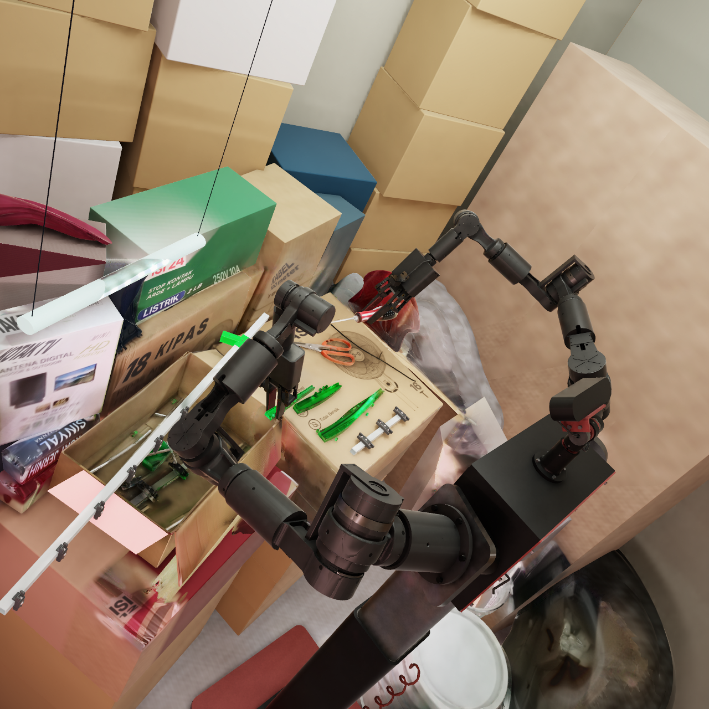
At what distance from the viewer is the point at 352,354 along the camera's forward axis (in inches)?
76.03

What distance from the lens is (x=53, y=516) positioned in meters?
1.28

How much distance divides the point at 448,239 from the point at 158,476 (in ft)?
3.04

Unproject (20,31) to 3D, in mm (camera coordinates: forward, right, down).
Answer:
(1324, -688, -664)

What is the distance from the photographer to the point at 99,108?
60.70 inches

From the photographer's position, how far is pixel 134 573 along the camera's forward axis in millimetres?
1270

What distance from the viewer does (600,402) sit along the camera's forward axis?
1114 mm

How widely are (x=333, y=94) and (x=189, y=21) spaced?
78.4cm

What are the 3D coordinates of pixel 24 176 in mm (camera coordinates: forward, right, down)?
(1564, -801, -432)

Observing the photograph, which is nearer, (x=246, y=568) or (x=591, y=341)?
(x=591, y=341)

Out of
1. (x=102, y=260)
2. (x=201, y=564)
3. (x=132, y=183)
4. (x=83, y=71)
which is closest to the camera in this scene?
(x=102, y=260)

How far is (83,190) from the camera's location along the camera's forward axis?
1.66 meters

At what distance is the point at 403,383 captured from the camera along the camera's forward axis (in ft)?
6.43

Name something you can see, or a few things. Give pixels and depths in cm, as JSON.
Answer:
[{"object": "green plastic holder", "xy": [302, 405], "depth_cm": 170.0}, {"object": "white pole", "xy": [36, 569], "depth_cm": 104.6}]

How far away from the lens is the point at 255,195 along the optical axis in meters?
1.53

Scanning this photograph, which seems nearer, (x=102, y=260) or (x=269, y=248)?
(x=102, y=260)

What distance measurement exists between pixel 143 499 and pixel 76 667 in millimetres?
386

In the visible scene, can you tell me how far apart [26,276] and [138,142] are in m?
0.70
